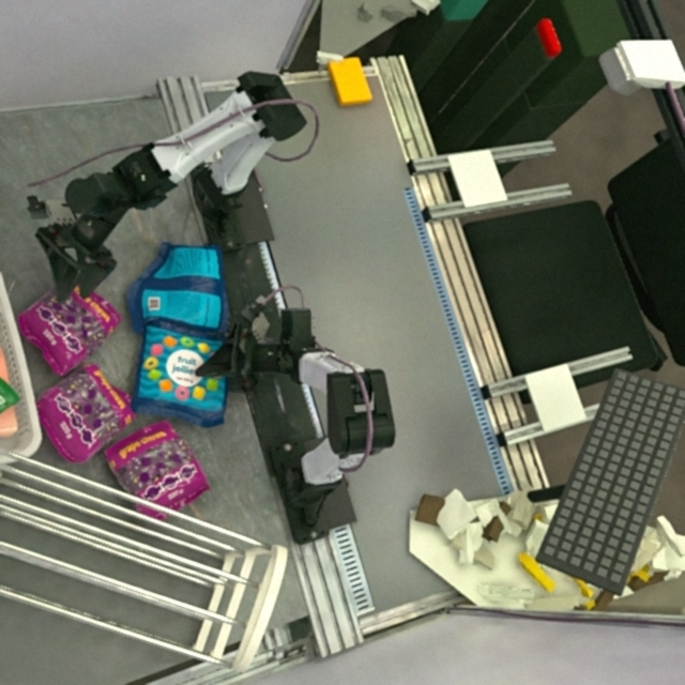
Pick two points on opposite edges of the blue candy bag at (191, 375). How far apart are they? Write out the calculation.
Real span ≈ 17.4 cm
Endpoints: (137, 366), (227, 381)
Span in pixels = √((227 − 137)² + (381 − 366)²) = 91 px
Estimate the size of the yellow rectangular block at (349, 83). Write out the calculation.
Real span ≈ 10.6 cm
Endpoints: (342, 61), (356, 103)
Span in pixels = √((356 − 342)² + (103 − 61)²) = 44 px
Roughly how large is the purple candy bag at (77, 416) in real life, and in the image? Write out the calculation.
Real span ≈ 15.2 cm
Endpoints: (50, 438), (114, 387)
Span in pixels = √((114 − 50)² + (438 − 387)²) = 82 px
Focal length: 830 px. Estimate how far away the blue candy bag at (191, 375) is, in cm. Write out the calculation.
Distance = focal length × real span ÷ span in pixels = 830 × 17.4 ÷ 91 = 158.7 cm
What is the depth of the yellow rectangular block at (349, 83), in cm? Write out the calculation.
Distance = focal length × real span ÷ span in pixels = 830 × 10.6 ÷ 44 = 200.0 cm
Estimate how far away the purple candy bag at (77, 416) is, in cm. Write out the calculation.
Distance = focal length × real span ÷ span in pixels = 830 × 15.2 ÷ 82 = 153.9 cm
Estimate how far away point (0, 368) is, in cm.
143.6
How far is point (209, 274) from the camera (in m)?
1.631
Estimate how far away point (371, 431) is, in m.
1.236
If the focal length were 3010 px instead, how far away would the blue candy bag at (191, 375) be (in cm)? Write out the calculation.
Distance = focal length × real span ÷ span in pixels = 3010 × 17.4 ÷ 91 = 575.5 cm
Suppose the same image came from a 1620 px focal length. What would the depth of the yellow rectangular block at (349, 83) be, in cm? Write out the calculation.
Distance = focal length × real span ÷ span in pixels = 1620 × 10.6 ÷ 44 = 390.3 cm
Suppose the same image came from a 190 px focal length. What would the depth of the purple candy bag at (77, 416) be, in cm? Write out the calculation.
Distance = focal length × real span ÷ span in pixels = 190 × 15.2 ÷ 82 = 35.2 cm
